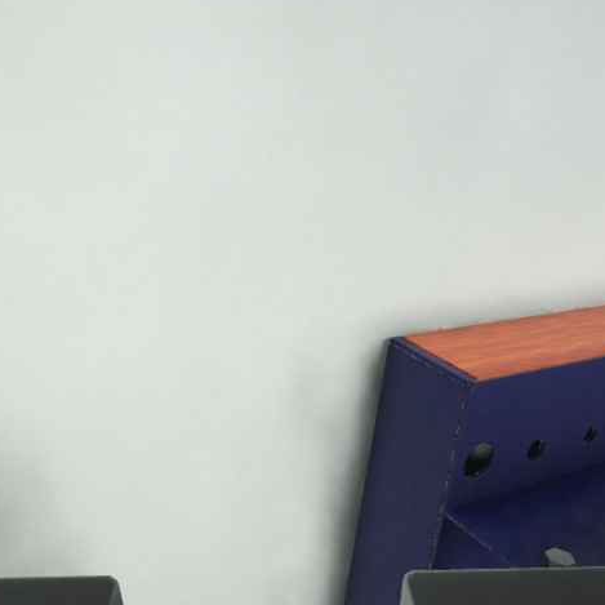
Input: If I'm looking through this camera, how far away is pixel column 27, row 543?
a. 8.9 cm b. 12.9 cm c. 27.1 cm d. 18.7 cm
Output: d.
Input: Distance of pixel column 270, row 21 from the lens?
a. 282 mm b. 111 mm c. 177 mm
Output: c.
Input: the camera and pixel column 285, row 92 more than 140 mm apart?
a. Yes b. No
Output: a.
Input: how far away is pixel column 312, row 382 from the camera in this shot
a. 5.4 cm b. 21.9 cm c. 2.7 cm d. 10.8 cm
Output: b.
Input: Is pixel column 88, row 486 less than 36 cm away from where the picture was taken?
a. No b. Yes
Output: b.
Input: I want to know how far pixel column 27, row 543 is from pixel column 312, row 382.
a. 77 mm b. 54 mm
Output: a.
